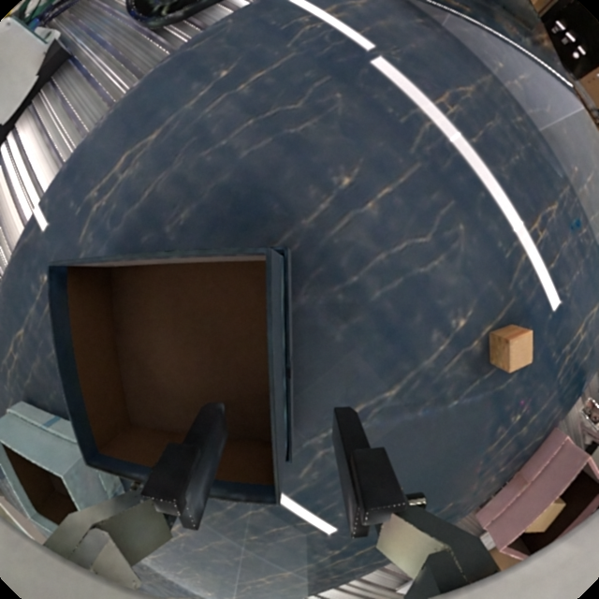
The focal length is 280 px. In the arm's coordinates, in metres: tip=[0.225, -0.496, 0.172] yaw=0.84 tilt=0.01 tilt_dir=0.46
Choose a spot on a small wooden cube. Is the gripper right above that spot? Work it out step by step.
Small wooden cube: pixel (512, 351)
Going straight down, the gripper lands at: (285, 357)
Gap right in the picture ≈ 0.181 m
Gap up in the picture ≈ 0.003 m
Picture right, in the arm's axes = (cos(yaw), sin(yaw)) = (cos(0.84), sin(0.84)) = (0.667, 0.745)
Picture up, in the arm's axes = (-sin(yaw), cos(yaw)) = (-0.745, 0.667)
Move = gap right * picture right + gap up * picture up = 0.181 * (0.667, 0.745) + 0.003 * (-0.745, 0.667) = (0.118, 0.137) m
Target = tip + move = (0.225, -0.496) + (0.118, 0.137) = (0.343, -0.359) m
Length of the move = sqrt(0.118^2 + 0.137^2) = 0.181 m
Lined up (within 0.02 m)? 0.181 >= 0.02, so no
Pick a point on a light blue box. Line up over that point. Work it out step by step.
Light blue box: pixel (39, 416)
Going straight down, the gripper lands at: (285, 357)
Gap right in the picture ≈ -0.280 m
Gap up in the picture ≈ -0.087 m
Picture right, in the arm's axes = (cos(yaw), sin(yaw)) = (cos(0.84), sin(0.84)) = (0.667, 0.745)
Picture up, in the arm's axes = (-sin(yaw), cos(yaw)) = (-0.745, 0.667)
Move = gap right * picture right + gap up * picture up = -0.280 * (0.667, 0.745) + (-0.087) * (-0.745, 0.667) = (-0.122, -0.267) m
Target = tip + move = (0.225, -0.496) + (-0.122, -0.267) = (0.103, -0.763) m
Length of the move = sqrt((-0.122)^2 + (-0.267)^2) = 0.294 m
Lined up before the move (within 0.02 m)? 0.294 >= 0.02, so no
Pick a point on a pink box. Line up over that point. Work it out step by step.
Pink box: pixel (526, 471)
Going straight down, the gripper lands at: (285, 357)
Gap right in the picture ≈ 0.285 m
Gap up in the picture ≈ -0.167 m
Picture right, in the arm's axes = (cos(yaw), sin(yaw)) = (cos(0.84), sin(0.84)) = (0.667, 0.745)
Picture up, in the arm's axes = (-sin(yaw), cos(yaw)) = (-0.745, 0.667)
Move = gap right * picture right + gap up * picture up = 0.285 * (0.667, 0.745) + (-0.167) * (-0.745, 0.667) = (0.315, 0.101) m
Target = tip + move = (0.225, -0.496) + (0.315, 0.101) = (0.540, -0.395) m
Length of the move = sqrt(0.315^2 + 0.101^2) = 0.331 m
Lined up before the move (within 0.02 m)? 0.331 >= 0.02, so no
